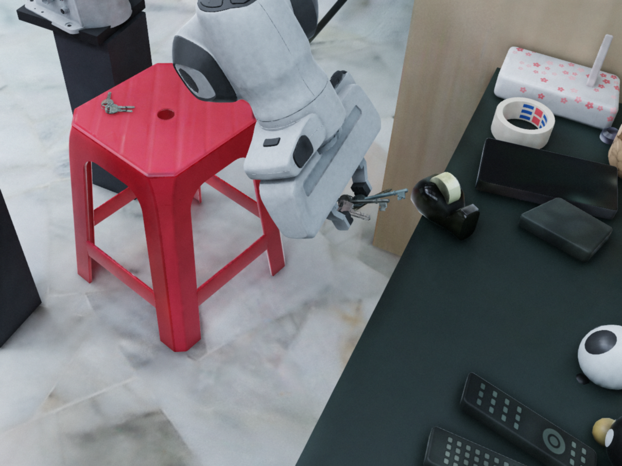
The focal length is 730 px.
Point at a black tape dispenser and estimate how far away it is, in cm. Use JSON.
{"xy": [431, 190], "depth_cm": 100.5}
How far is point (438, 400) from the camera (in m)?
0.843
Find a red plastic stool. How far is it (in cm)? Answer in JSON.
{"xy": [142, 155], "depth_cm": 129.2}
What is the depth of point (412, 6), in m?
2.541
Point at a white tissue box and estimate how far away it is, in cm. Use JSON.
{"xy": [544, 74], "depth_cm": 121.2}
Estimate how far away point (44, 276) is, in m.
1.659
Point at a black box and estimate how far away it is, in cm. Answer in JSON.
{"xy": [535, 164], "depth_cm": 109.6}
